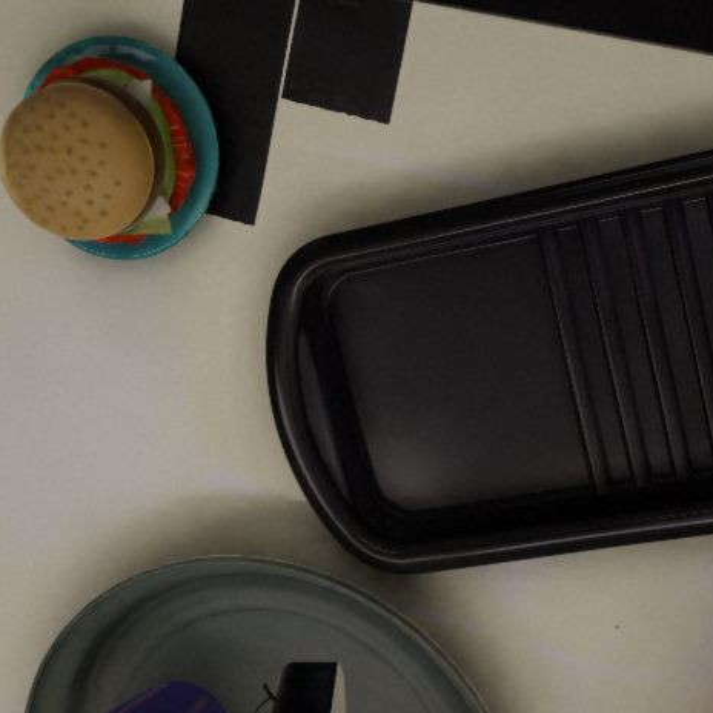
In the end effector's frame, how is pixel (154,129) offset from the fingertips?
14.9 cm left, 5.4 cm up, 40.0 cm forward.

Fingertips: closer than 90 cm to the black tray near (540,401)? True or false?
True.

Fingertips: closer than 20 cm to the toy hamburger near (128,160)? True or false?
False.

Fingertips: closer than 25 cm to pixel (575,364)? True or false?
False.

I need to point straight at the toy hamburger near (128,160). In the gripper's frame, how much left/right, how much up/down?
15.6 cm left, 4.3 cm up.

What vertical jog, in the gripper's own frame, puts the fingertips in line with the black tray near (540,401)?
6.2 cm down.

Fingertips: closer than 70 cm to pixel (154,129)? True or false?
True.

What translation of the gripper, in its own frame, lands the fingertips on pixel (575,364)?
2.8 cm right, 4.4 cm down, 40.4 cm forward.

